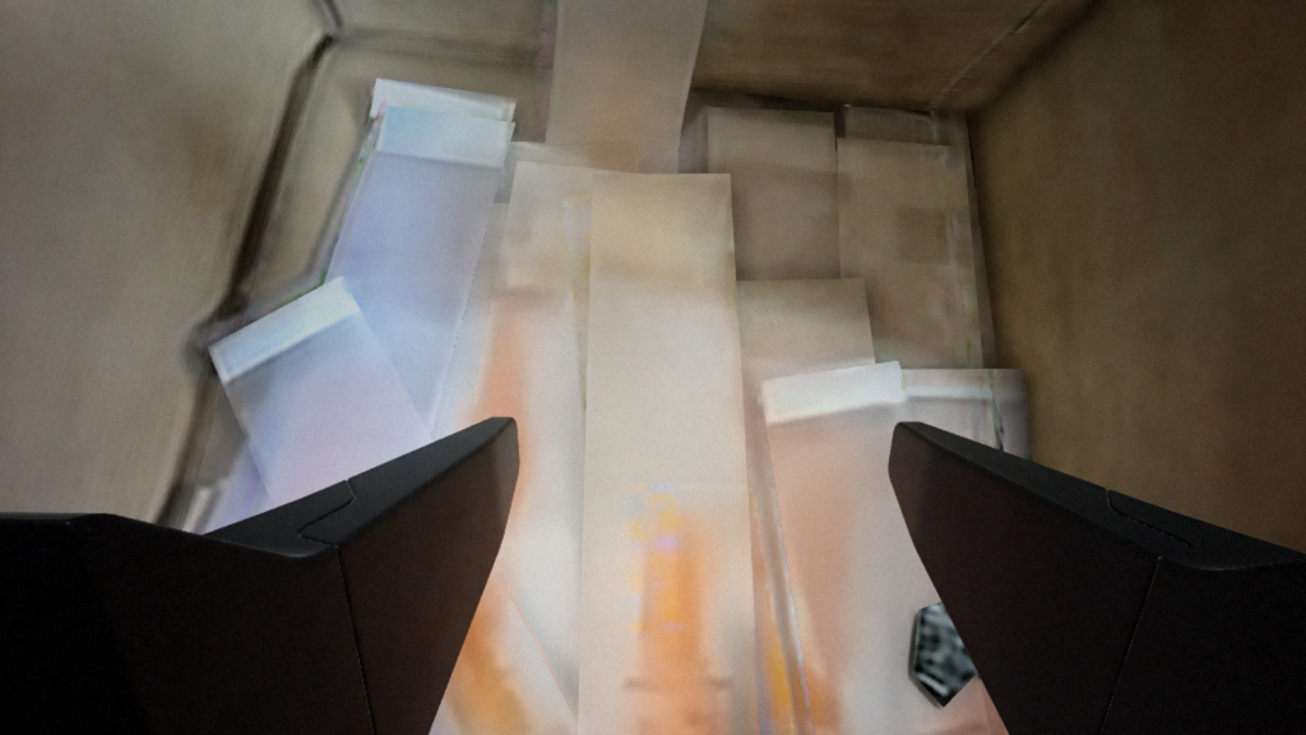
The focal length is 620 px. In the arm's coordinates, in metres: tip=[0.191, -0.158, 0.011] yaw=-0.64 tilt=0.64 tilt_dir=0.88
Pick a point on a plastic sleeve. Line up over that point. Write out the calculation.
Plastic sleeve: pixel (412, 239)
Going straight down, the gripper lands at: (677, 488)
Gap right in the picture: about -0.085 m
Gap up in the picture: about 0.077 m
Picture right, in the arm's axes = (cos(yaw), sin(yaw)) = (cos(-0.64), sin(-0.64)) = (0.802, -0.597)
Picture up, in the arm's axes = (-sin(yaw), cos(yaw)) = (0.597, 0.802)
Move = gap right * picture right + gap up * picture up = -0.085 * (0.802, -0.597) + 0.077 * (0.597, 0.802) = (-0.022, 0.112) m
New position = tip + move = (0.191, -0.158) + (-0.022, 0.112) = (0.169, -0.046) m
Distance to move = sqrt((-0.022)^2 + 0.112^2) = 0.114 m
Lined up before the move (within 0.02 m)? 0.114 >= 0.02, so no
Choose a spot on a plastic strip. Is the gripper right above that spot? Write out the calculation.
Plastic strip: pixel (684, 393)
Going straight down, the gripper lands at: (677, 488)
Gap right in the picture: about 0.002 m
Gap up in the picture: about 0.028 m
Picture right, in the arm's axes = (cos(yaw), sin(yaw)) = (cos(-0.64), sin(-0.64)) = (0.802, -0.597)
Picture up, in the arm's axes = (-sin(yaw), cos(yaw)) = (0.597, 0.802)
Move = gap right * picture right + gap up * picture up = 0.002 * (0.802, -0.597) + 0.028 * (0.597, 0.802) = (0.018, 0.021) m
New position = tip + move = (0.191, -0.158) + (0.018, 0.021) = (0.209, -0.137) m
Distance to move = sqrt(0.018^2 + 0.021^2) = 0.028 m
Lined up (within 0.02 m)? 0.028 >= 0.02, so no
